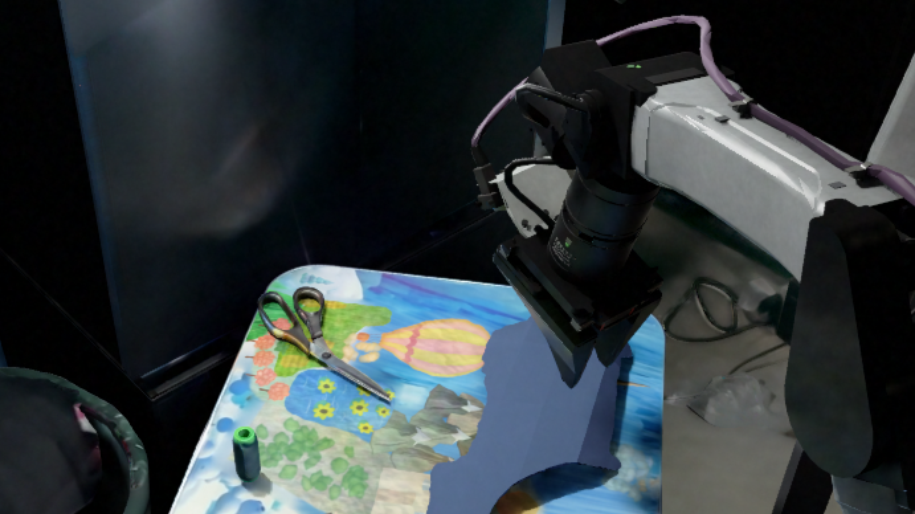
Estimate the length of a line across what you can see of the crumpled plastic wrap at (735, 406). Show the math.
Real span ≈ 9.4 cm
Endpoints: (709, 381), (752, 423)
Span in the image = √((752 - 709)² + (423 - 381)²) = 60 px
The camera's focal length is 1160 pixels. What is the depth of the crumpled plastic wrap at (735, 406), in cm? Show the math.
Distance = focal length × real span / span in the image = 1160 × 9.4 / 60 = 181.7 cm
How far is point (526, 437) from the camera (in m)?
0.985
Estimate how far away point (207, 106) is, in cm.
111.2
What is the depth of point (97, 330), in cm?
128.0
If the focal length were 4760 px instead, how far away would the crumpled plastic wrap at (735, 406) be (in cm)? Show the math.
Distance = focal length × real span / span in the image = 4760 × 9.4 / 60 = 745.7 cm
